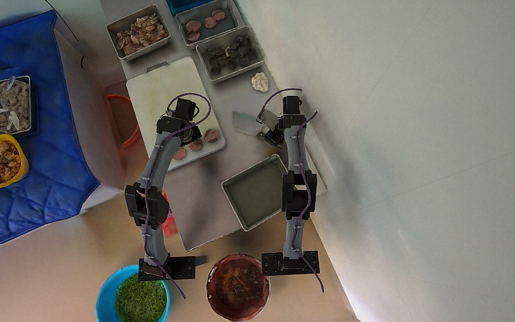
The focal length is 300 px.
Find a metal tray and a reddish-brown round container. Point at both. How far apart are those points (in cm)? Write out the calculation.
Metal tray: pixel (253, 205), depth: about 117.1 cm
Reddish-brown round container: pixel (245, 278), depth: about 157.3 cm
Gap in the image plane: about 44.4 cm
Depth gap = 157.3 - 117.1 = 40.2 cm
Distance = sqrt(gap in the image plane^2 + depth gap^2) = sqrt(44.4^2 + 40.2^2) = 59.9 cm
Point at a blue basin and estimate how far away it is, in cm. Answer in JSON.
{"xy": [106, 290], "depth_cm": 160.9}
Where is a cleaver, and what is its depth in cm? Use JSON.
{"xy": [246, 121], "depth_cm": 126.4}
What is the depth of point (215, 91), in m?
1.309
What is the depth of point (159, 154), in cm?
83.1
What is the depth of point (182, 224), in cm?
116.0
